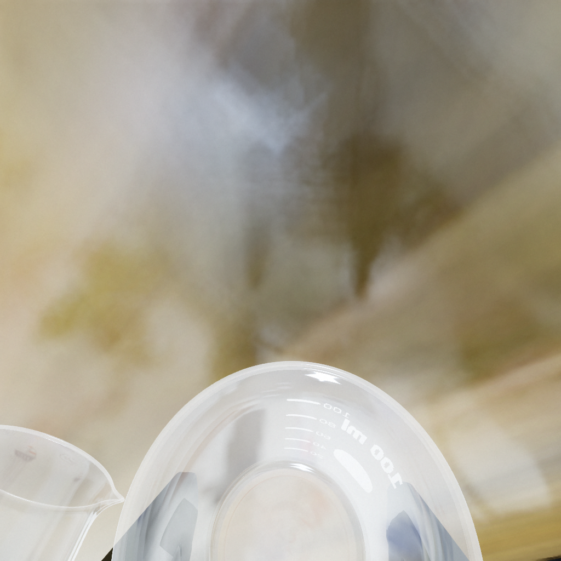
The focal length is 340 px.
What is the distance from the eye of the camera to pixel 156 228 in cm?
10.5

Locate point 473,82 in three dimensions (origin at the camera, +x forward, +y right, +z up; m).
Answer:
(0.077, 0.043, 0.044)

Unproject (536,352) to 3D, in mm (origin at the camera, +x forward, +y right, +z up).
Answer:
(118, 88, -25)

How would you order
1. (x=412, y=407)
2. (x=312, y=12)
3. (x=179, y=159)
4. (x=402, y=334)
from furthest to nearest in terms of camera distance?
(x=412, y=407) > (x=402, y=334) > (x=179, y=159) > (x=312, y=12)

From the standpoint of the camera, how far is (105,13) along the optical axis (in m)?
0.076

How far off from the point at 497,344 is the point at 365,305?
48 mm

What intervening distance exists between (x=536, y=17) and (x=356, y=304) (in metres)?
0.080

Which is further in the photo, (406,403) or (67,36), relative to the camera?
(406,403)

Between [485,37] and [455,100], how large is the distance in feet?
0.040

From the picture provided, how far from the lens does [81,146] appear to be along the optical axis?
94 millimetres

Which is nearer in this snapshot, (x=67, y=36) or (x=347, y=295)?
(x=67, y=36)

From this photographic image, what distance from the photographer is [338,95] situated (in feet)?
0.265

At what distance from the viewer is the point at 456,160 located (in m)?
0.086

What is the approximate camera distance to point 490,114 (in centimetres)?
8.0

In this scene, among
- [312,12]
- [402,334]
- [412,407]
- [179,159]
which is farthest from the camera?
[412,407]

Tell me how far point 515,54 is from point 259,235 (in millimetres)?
73

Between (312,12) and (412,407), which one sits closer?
(312,12)

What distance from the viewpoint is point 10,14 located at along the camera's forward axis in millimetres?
78

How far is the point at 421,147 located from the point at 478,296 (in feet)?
0.171

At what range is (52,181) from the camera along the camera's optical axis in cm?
10.0

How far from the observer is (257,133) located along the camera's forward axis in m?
0.087

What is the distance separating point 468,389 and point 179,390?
11.8 cm

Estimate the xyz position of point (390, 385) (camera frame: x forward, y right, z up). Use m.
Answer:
(0.134, 0.043, -0.041)
